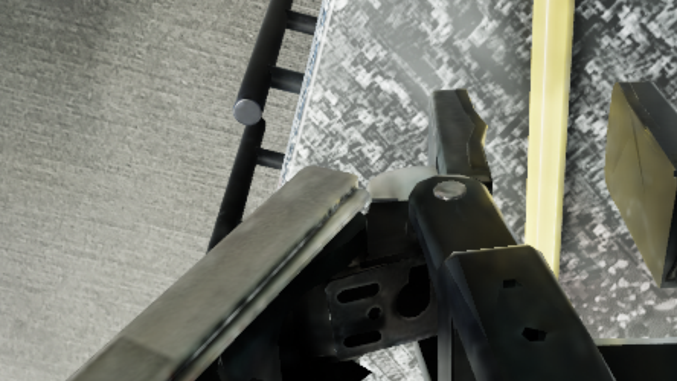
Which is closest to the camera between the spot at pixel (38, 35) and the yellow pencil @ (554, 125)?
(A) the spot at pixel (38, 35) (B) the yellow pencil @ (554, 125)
(B) the yellow pencil @ (554, 125)

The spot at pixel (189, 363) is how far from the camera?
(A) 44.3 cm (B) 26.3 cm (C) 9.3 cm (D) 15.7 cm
(C) 9.3 cm

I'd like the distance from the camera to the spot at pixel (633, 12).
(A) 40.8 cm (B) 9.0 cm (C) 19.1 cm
(C) 19.1 cm

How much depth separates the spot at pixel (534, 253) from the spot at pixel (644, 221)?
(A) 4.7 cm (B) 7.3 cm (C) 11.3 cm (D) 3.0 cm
(A) 4.7 cm

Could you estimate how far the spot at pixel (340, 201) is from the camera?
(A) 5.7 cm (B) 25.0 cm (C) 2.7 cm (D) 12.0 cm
(D) 12.0 cm

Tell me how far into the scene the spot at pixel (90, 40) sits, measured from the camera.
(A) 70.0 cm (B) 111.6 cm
(B) 111.6 cm

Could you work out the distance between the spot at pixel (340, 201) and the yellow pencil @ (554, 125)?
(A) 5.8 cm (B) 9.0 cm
(B) 9.0 cm

